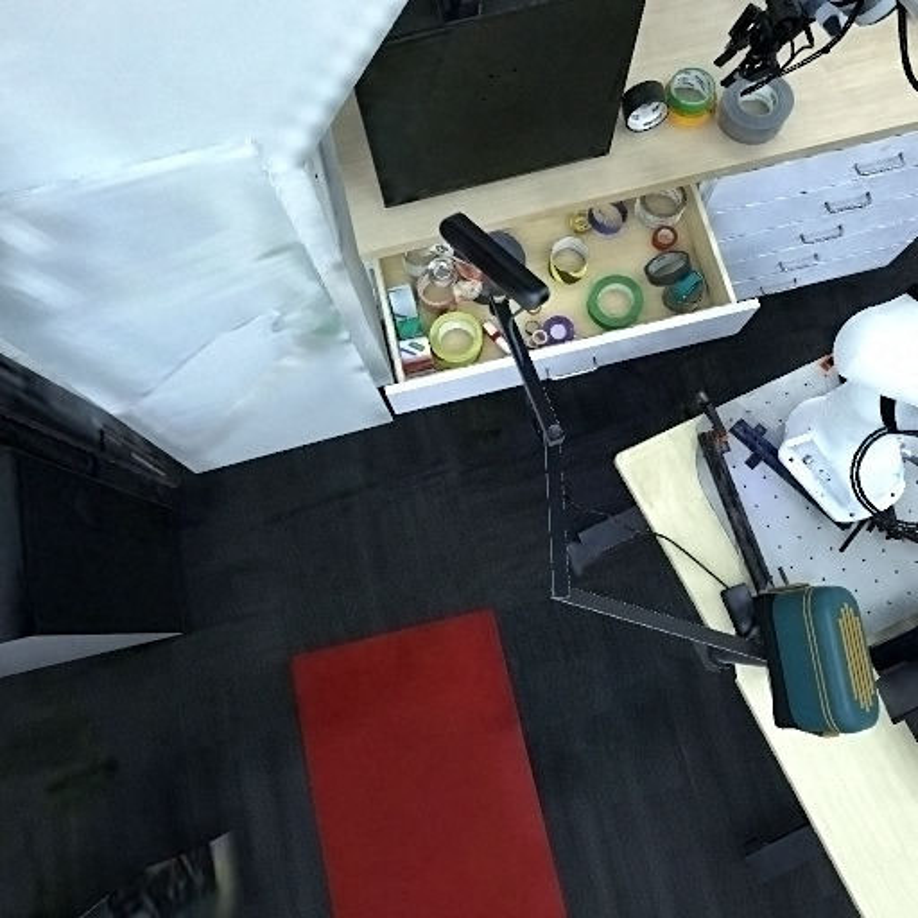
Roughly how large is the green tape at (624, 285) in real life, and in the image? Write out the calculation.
Physical size ≈ 12.3 cm
Edge pixels: (595, 322), (634, 283)
Size in pixels = √((634 - 595)² + (322 - 283)²) = 55 px
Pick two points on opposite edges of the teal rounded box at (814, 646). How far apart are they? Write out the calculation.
Physical size ≈ 18.4 cm
Edge pixels: (803, 582), (830, 736)
Size in pixels = √((830 - 803)² + (736 - 582)²) = 156 px
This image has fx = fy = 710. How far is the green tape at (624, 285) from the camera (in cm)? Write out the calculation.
Distance = focal length · physical size / size in pixels = 710 · 12.3 / 55 = 158.8 cm
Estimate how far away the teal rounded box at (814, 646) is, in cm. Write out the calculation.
Distance = focal length · physical size / size in pixels = 710 · 18.4 / 156 = 83.7 cm
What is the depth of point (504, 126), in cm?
130.3
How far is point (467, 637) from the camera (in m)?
2.100
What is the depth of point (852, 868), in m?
1.134
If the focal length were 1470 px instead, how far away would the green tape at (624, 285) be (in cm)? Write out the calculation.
Distance = focal length · physical size / size in pixels = 1470 · 12.3 / 55 = 328.7 cm
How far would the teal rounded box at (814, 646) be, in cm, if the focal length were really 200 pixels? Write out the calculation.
Distance = focal length · physical size / size in pixels = 200 · 18.4 / 156 = 23.6 cm
